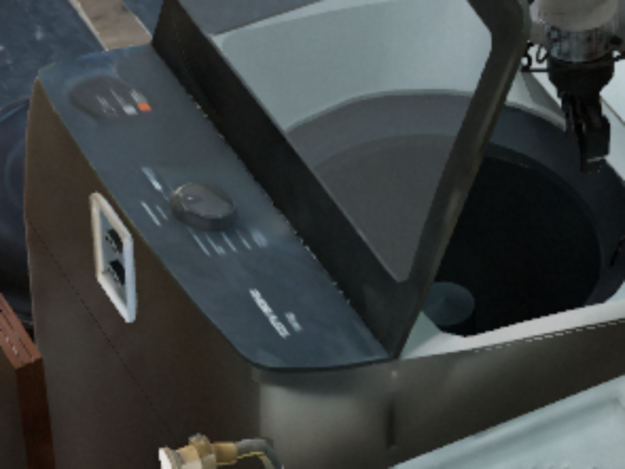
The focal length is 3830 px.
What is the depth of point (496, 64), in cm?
400.9
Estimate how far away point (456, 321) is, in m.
4.670
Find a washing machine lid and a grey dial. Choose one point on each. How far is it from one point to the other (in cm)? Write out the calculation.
Washing machine lid: pixel (299, 51), depth ≈ 431.6 cm
Grey dial: pixel (198, 209), depth ≈ 432.2 cm
Gap across the image ≈ 21.1 cm
Depth gap = 432.2 - 431.6 = 0.6 cm
Straight-line distance = √(gap across the image² + depth gap²) = √(21.1² + 0.6²) = 21.1 cm
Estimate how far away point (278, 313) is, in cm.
422.7
